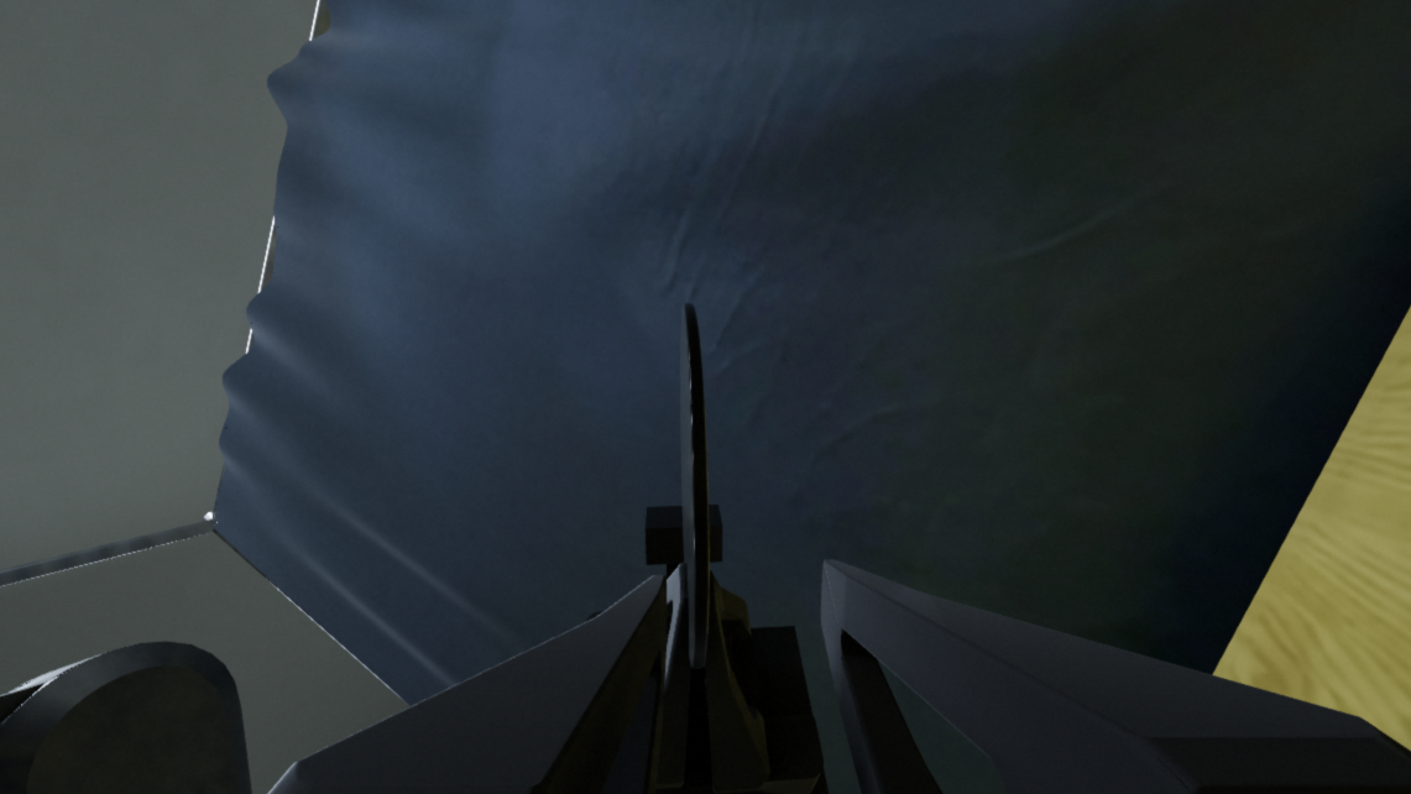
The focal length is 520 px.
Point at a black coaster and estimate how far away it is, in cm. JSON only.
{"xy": [694, 489], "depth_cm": 12.0}
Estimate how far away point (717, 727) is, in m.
0.172
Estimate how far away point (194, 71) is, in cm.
135.3
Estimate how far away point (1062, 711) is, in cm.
4.0
